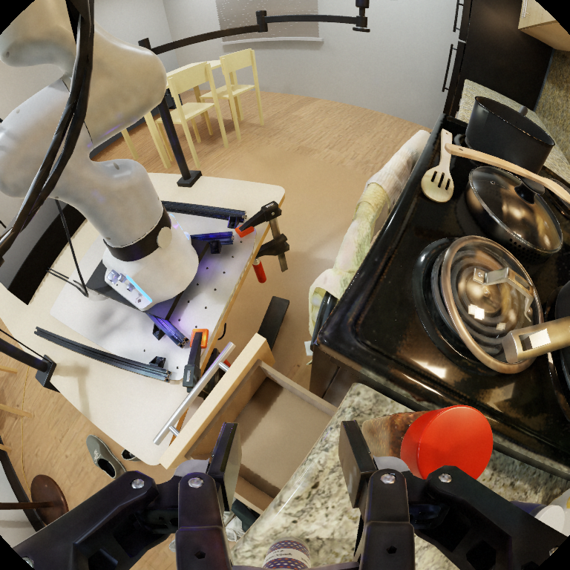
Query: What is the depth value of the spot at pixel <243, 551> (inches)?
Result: 6.9 in.
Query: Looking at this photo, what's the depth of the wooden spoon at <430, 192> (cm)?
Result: 34.3 cm.
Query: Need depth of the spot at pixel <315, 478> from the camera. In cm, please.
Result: 22.0 cm.
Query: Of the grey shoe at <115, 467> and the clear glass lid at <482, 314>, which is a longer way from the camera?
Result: The grey shoe.
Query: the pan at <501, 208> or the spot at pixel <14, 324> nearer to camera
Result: The pan at <501, 208>.
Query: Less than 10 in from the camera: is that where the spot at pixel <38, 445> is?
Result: No.
